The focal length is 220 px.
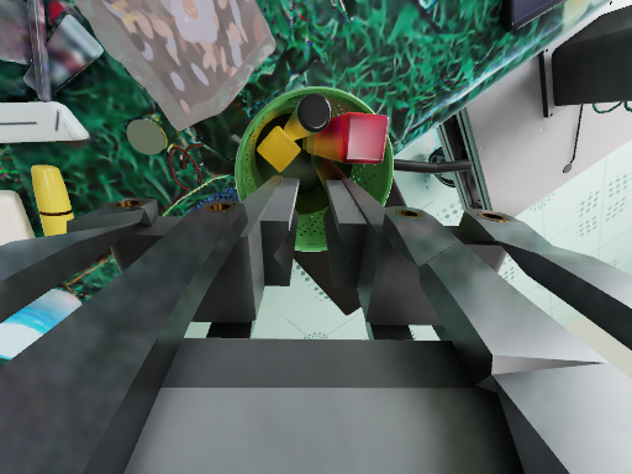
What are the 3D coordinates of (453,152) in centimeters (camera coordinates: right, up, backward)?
(43.6, 26.8, -70.4)

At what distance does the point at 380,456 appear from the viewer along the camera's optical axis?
1.6 cm

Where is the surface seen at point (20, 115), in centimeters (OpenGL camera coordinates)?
(-20.0, 8.2, -15.1)

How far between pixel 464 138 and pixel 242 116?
0.666 meters

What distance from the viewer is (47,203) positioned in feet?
0.560

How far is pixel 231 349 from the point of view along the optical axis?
0.075ft

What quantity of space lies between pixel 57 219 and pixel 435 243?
0.874ft

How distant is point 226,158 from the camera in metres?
0.198

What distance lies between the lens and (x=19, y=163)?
171 millimetres

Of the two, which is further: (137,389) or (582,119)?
(582,119)

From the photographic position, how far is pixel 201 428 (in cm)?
1.7

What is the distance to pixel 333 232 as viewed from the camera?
8.7cm

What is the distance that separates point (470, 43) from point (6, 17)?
13.12 inches

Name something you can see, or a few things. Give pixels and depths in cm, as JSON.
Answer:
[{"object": "yellow tapered cylinder", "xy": [49, 179], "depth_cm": 16.7}, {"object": "yellow rectangular case", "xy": [283, 147], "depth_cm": 12.9}, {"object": "red rectangular case", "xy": [333, 142], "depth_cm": 10.2}]

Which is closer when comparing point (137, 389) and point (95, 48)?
point (137, 389)

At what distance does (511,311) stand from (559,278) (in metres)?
0.017

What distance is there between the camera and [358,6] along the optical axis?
0.171 metres

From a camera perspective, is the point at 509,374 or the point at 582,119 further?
the point at 582,119
